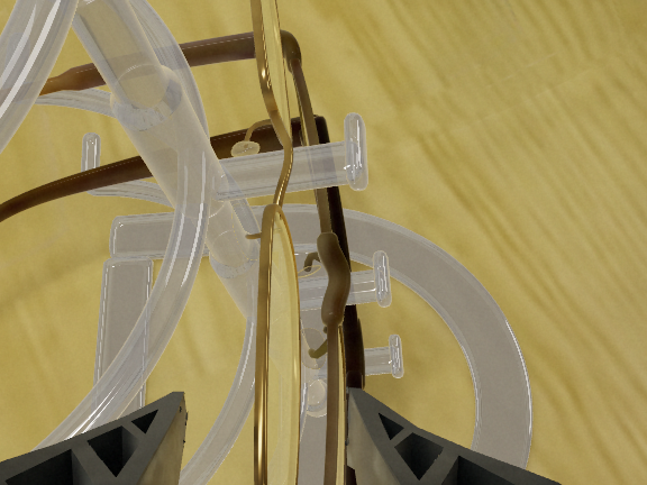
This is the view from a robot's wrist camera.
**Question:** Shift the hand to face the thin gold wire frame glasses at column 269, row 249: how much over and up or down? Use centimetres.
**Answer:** right 0.0 cm, up 2.3 cm

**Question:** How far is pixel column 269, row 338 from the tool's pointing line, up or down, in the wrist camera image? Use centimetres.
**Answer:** up 1.2 cm

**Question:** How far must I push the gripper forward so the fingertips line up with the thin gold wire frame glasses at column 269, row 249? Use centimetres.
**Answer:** about 1.8 cm

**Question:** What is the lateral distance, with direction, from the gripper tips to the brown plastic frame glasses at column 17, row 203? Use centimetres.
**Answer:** left 7.8 cm

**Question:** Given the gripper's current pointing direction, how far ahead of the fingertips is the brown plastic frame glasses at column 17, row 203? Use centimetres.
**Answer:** about 16.0 cm

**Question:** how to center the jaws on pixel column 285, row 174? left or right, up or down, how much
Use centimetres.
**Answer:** right 0.3 cm, up 3.1 cm

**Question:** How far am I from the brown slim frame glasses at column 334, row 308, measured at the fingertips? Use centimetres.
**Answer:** about 7.2 cm

